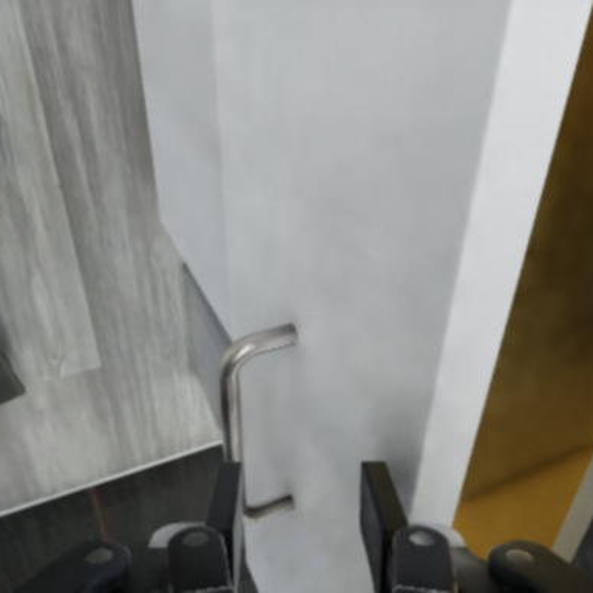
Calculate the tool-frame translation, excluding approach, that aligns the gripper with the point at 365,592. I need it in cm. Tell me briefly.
You'd move 2.5cm to the right and 6.0cm down.
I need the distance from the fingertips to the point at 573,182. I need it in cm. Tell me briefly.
I'd put it at 21.5cm.
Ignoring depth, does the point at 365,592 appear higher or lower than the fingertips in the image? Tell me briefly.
The point at 365,592 is lower in the image.
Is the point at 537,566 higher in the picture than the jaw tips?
No.
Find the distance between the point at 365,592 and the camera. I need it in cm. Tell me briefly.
The point at 365,592 sits about 21.9cm away.
